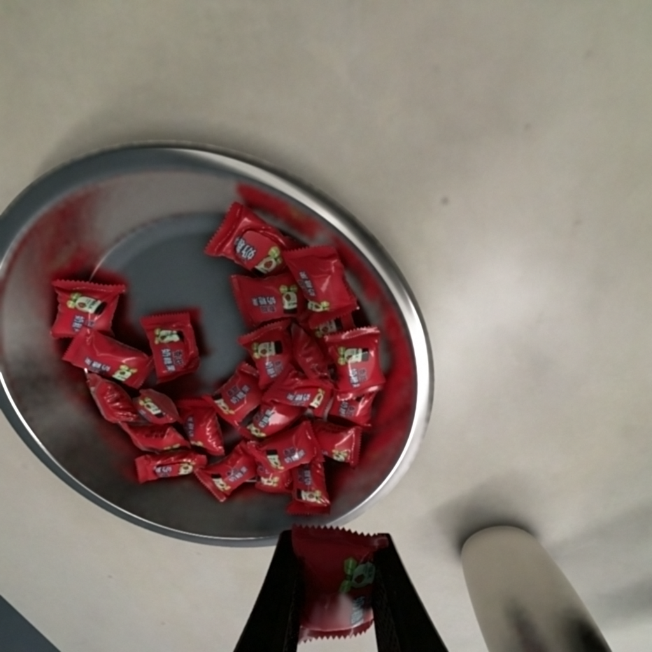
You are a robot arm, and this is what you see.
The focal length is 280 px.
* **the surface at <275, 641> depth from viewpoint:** 6.5 cm
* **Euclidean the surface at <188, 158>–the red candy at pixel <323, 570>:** 14.8 cm
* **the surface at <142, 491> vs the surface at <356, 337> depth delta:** 4.0 cm
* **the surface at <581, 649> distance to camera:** 15.2 cm
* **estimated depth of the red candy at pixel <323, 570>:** 8.4 cm
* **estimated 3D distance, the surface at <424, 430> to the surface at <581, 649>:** 15.2 cm
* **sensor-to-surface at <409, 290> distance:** 12.0 cm
